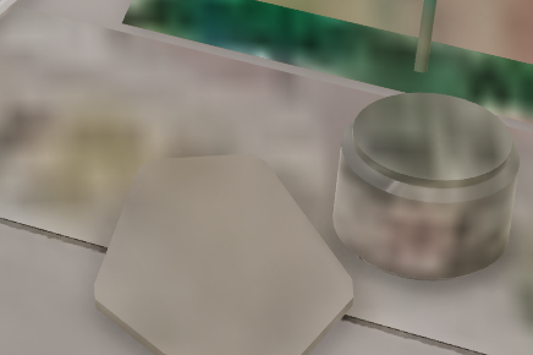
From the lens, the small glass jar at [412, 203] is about 0.47 m away.
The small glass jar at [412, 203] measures 0.05 m across.
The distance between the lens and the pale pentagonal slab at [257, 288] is 0.48 m.
